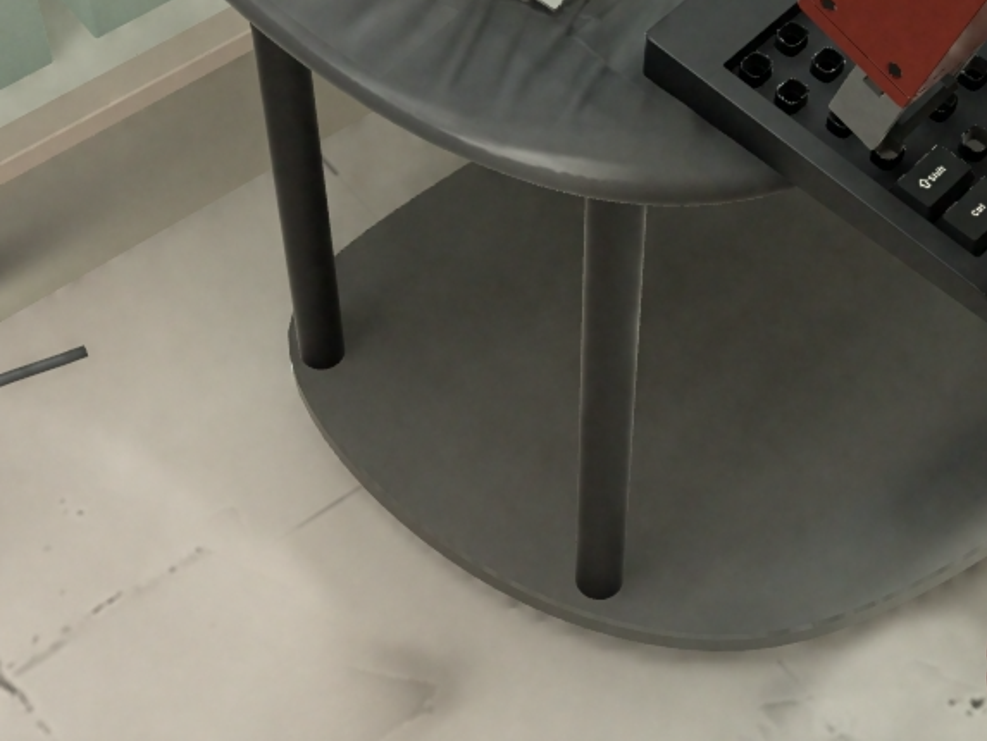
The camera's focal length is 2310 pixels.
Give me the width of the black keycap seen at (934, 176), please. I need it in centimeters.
1.7 centimetres
